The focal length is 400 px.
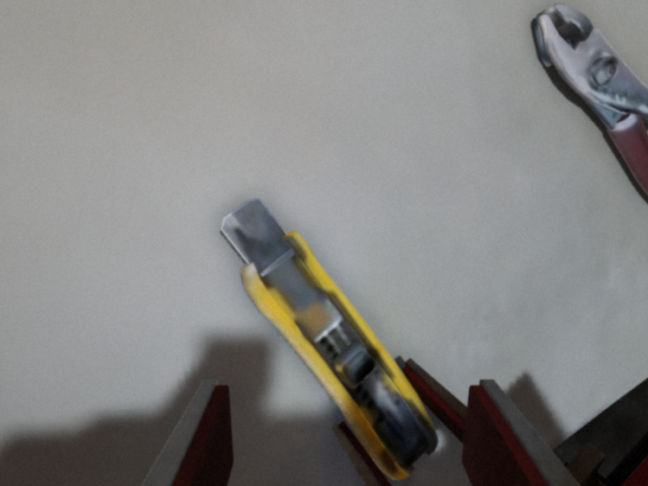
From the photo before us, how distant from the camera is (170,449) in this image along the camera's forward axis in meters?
0.077

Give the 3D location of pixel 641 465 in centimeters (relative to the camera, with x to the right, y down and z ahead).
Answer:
(10.6, 7.4, 13.5)

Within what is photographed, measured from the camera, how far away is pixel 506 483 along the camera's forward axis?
0.080 metres

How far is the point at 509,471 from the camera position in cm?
7.9

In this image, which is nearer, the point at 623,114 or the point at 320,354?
the point at 320,354

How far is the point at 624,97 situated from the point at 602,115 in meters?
0.018

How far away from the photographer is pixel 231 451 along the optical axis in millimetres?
102

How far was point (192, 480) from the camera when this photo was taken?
7.2 cm

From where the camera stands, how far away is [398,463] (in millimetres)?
197

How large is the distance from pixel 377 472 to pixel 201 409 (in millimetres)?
109

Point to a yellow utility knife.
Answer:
(343, 367)

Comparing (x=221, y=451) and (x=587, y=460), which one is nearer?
(x=221, y=451)

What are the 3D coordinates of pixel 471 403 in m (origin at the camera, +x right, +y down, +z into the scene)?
(0.036, 0.039, 0.099)

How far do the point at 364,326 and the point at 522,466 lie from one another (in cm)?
11.1

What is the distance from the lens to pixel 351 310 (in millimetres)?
181

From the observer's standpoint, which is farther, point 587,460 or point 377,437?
point 377,437

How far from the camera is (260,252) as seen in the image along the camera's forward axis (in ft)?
0.562

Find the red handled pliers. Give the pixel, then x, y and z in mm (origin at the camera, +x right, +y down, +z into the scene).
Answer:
(594, 66), at (150, -98, 223)

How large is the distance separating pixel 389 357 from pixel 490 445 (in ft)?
0.338
